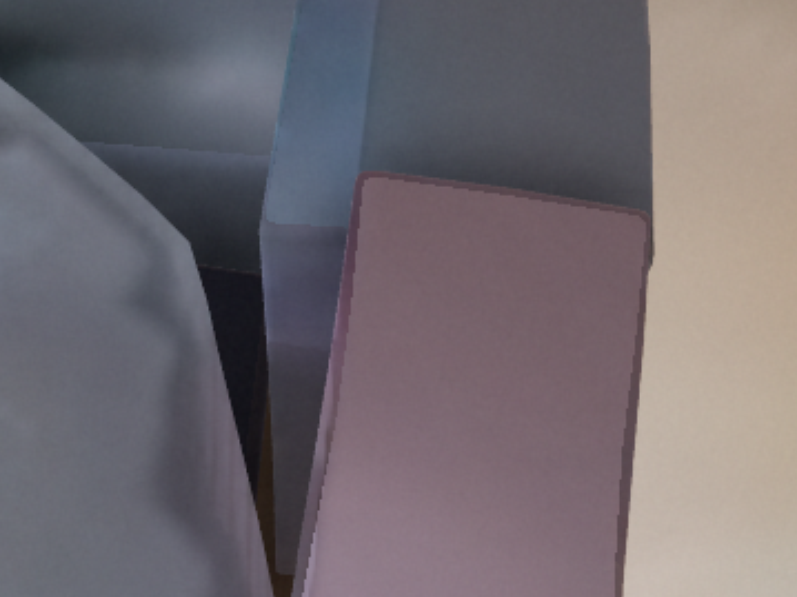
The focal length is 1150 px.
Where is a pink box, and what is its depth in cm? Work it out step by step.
Position in the image: (427, 449)
Endpoints: (306, 507), (626, 549)
Span in pixels = √((626 − 306)² + (549 − 507)²) = 323 px
Actual span ≈ 3.6 cm
Depth = focal length × actual span / span in pixels = 1150 × 3.6 / 323 = 12.8 cm
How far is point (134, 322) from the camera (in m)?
0.16
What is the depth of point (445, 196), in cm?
13.0
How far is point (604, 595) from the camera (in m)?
0.12
